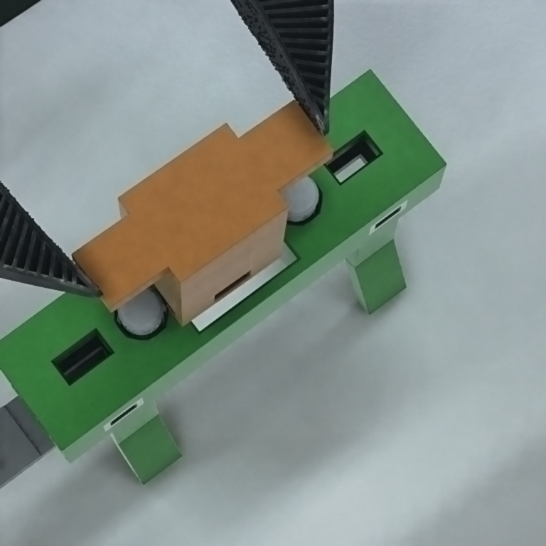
Which is closer to where the photo was taken from, the surface at <279, 194> or the surface at <2, 111>? surface at <279, 194>
How far is it from the surface at <2, 111> over to the surface at <66, 371>? Give it in centimetres. Digits only. 14.2
I'd like the distance from the camera to the surface at <66, 371>. Give it in centimetres. Digits only. 75.1
Please compute the straight-line distance between the surface at <279, 194> and the surface at <8, 175>. Give it in centimetres. Digits only. 21.4
What is the true 3D distance from the surface at <275, 102> to the surface at <379, 59>? Give it in centimetres. Digits only. 4.4
what is distance of the surface at <275, 102> to the camera
Give it in centimetres. Digits only. 85.2
Is the surface at <529, 294> less than 200 cm from the camera? (Y/N) Y
Estimate the distance from the camera to the surface at <8, 175>. Give it in centimetres. Digits only. 84.5
